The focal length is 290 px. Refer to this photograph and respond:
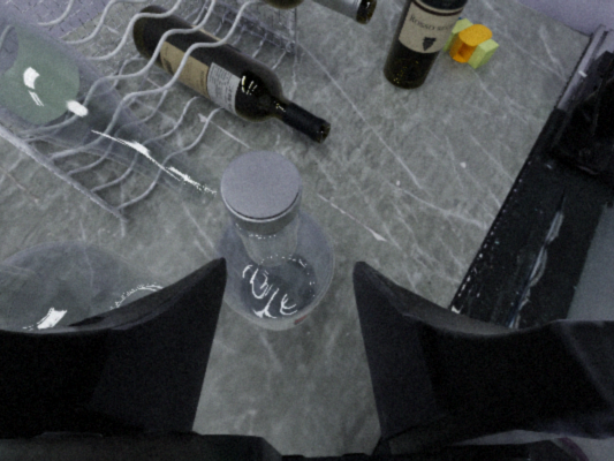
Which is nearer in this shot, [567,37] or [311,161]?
[311,161]

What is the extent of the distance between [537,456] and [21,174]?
2.162ft

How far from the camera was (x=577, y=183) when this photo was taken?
1.369 ft

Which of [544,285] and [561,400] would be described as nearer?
[561,400]

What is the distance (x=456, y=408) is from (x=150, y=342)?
76 millimetres

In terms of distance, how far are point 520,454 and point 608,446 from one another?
39.2cm

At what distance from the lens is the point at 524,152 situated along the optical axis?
1.434 ft

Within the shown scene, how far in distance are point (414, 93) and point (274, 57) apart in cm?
23.7

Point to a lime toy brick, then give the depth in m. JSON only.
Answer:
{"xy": [484, 52], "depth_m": 0.470}

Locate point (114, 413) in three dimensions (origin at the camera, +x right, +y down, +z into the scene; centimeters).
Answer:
(-4.2, 4.0, 6.4)

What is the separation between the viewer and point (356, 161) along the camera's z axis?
16.26 inches

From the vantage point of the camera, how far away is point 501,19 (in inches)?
21.76

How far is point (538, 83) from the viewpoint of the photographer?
0.494 m

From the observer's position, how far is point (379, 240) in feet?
1.217

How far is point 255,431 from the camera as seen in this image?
0.947ft

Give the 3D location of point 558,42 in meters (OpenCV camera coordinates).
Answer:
(0.470, -0.352, 0.538)

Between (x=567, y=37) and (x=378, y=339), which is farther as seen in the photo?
(x=567, y=37)

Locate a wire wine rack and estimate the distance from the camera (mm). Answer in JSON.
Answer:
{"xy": [138, 93], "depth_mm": 285}

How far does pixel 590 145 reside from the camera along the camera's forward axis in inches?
16.08

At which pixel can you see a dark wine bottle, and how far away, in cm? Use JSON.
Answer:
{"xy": [436, 21], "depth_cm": 36.6}
